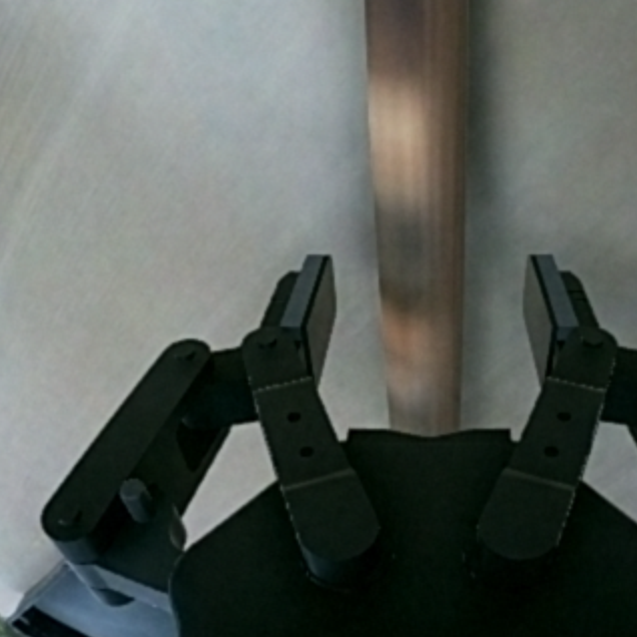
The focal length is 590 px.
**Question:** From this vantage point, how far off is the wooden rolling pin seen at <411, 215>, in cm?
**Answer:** ~15.4 centimeters

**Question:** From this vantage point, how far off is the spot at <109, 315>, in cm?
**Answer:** ~23.5 centimeters

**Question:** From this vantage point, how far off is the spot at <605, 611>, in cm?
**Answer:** ~7.3 centimeters

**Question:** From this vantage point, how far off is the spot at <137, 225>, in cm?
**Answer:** ~20.5 centimeters

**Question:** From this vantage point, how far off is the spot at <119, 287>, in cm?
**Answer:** ~22.4 centimeters

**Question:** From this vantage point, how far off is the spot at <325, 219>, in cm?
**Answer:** ~19.0 centimeters

